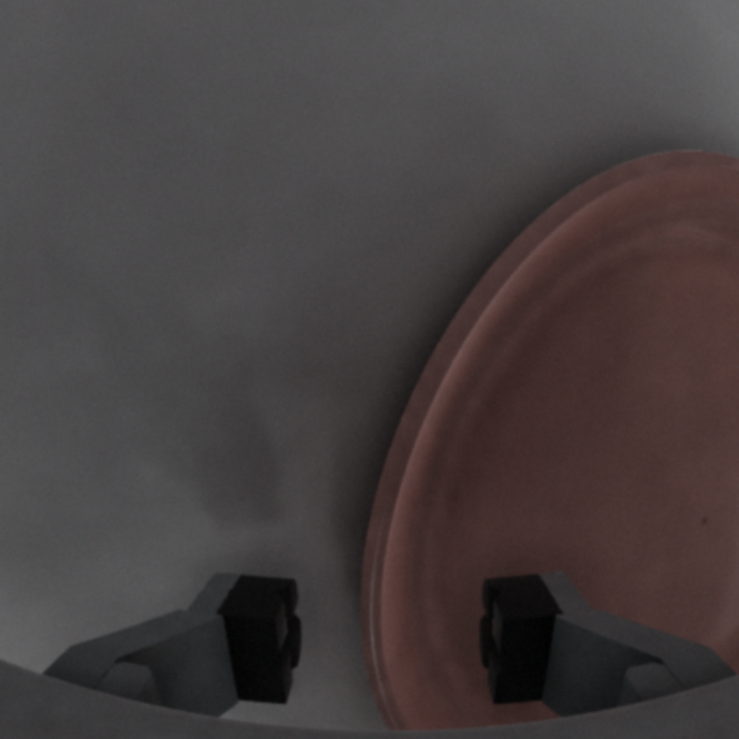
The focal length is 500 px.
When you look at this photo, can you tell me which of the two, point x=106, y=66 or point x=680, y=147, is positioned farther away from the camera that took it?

point x=680, y=147

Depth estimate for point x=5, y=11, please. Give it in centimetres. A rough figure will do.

9

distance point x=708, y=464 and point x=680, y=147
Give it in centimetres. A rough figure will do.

9

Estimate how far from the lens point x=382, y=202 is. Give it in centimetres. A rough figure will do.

10

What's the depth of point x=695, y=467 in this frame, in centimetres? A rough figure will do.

12

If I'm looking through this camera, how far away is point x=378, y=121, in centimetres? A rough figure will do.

10

